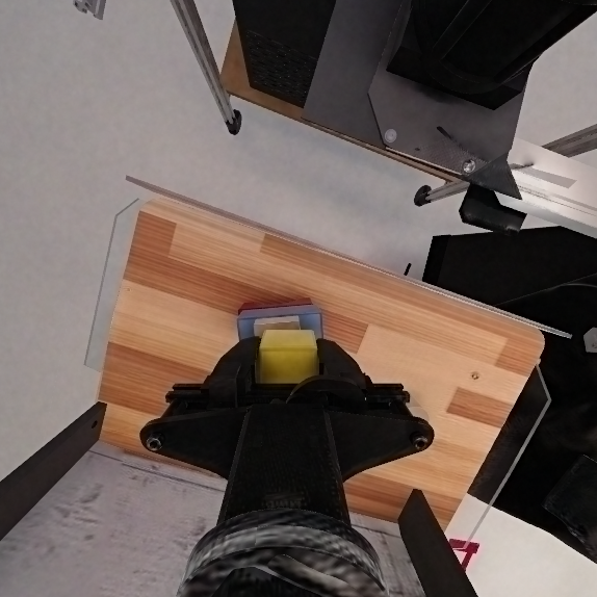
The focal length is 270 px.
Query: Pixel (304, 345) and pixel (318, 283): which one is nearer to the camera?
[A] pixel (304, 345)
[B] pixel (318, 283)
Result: [A]
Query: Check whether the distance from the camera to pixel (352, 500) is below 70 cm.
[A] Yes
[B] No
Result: [A]
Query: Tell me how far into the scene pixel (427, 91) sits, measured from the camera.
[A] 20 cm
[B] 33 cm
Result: [A]
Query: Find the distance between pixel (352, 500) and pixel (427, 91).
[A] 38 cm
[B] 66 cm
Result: [A]
